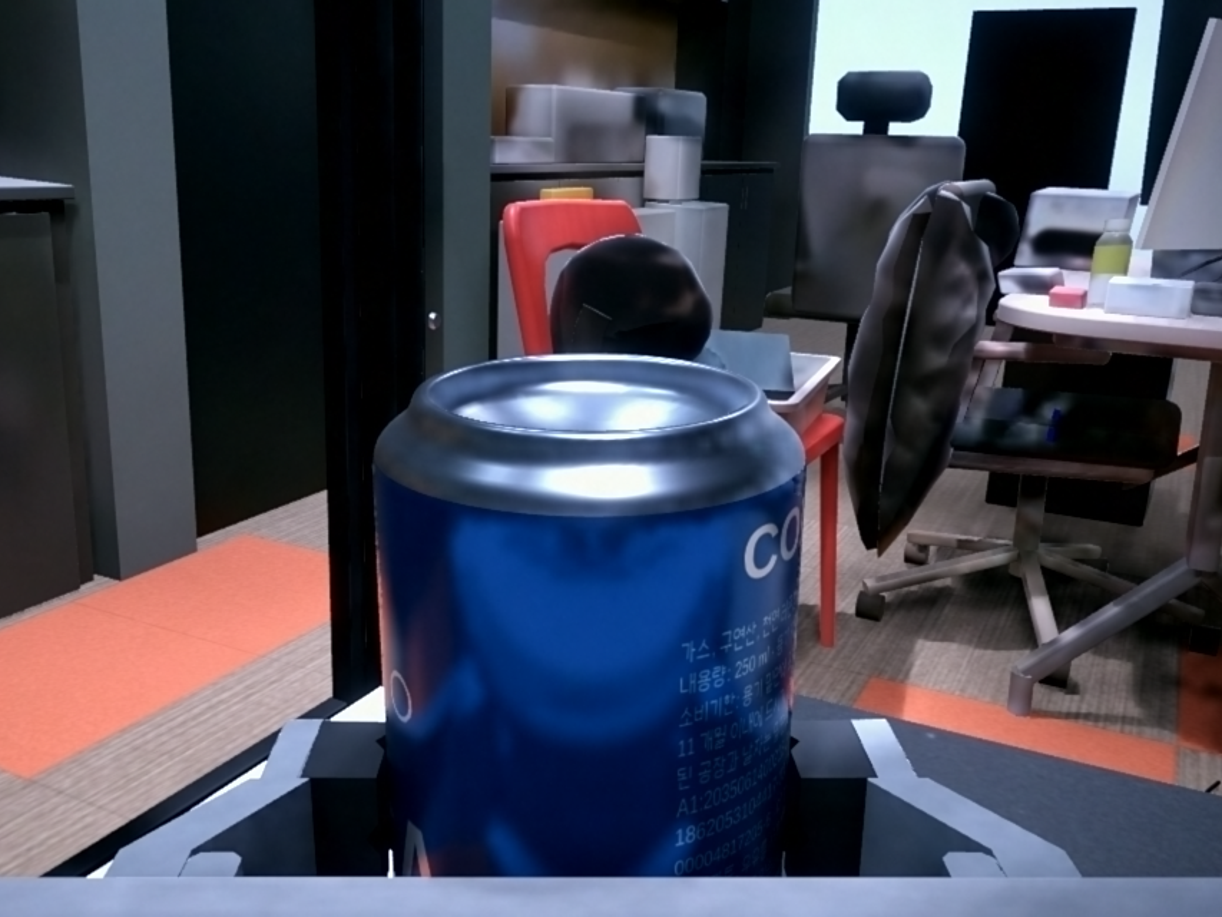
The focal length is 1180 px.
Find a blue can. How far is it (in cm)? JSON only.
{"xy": [641, 605], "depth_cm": 12.2}
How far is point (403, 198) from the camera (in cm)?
48.6
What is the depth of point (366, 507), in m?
0.501
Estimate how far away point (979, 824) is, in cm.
13.4
